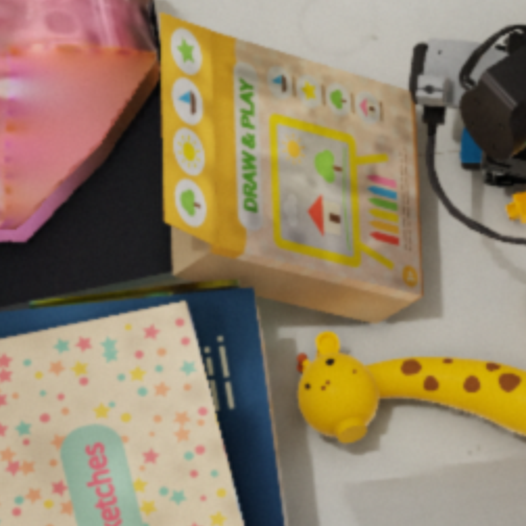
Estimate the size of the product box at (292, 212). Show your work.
Actual size ≈ 18.5 cm
Endpoints: (292, 54), (292, 304)
Apparent size = 304 - 54 = 250 px
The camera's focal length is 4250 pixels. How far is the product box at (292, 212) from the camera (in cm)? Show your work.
Depth = focal length · actual size / apparent size = 4250 · 18.5 / 250 = 314.5 cm
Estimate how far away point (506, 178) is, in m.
3.212
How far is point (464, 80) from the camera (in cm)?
305.4
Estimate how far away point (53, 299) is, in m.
3.083
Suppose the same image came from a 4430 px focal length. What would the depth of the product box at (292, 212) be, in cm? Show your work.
Depth = focal length · actual size / apparent size = 4430 · 18.5 / 250 = 327.8 cm
